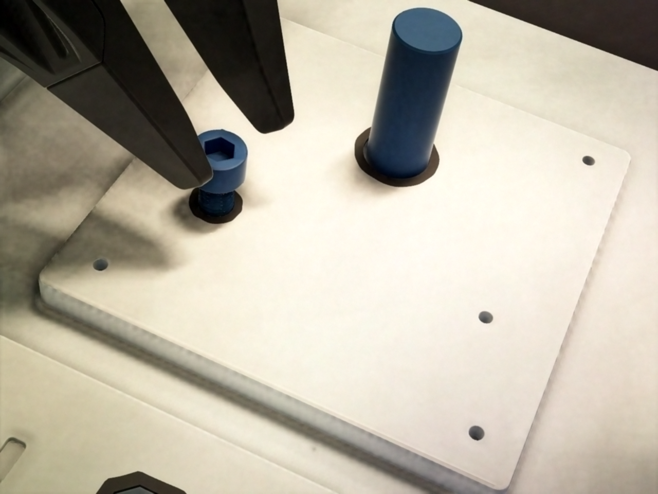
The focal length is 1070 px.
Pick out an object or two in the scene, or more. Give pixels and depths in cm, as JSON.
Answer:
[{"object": "small blue cylinder", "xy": [393, 138], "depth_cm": 25.8}]

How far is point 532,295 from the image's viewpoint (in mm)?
248

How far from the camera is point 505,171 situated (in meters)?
0.272

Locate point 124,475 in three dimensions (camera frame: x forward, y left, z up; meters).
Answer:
(0.208, 0.040, -0.044)

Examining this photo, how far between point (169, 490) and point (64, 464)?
2.1cm

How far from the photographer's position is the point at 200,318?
23.3 centimetres

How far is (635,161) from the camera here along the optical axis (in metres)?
0.293

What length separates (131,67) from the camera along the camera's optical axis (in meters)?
0.211

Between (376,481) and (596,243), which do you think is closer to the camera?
(376,481)

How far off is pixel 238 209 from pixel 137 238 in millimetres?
25

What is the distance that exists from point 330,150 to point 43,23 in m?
0.083

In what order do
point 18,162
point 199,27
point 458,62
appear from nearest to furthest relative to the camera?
point 199,27, point 18,162, point 458,62

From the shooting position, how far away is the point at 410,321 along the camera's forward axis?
23.9 cm

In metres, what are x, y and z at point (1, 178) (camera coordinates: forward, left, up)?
(0.263, 0.080, 0.017)

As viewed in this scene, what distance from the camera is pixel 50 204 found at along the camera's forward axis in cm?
26.0

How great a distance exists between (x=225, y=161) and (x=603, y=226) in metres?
0.096

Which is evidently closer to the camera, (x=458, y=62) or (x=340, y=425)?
(x=340, y=425)

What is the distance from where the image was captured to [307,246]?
0.249 m
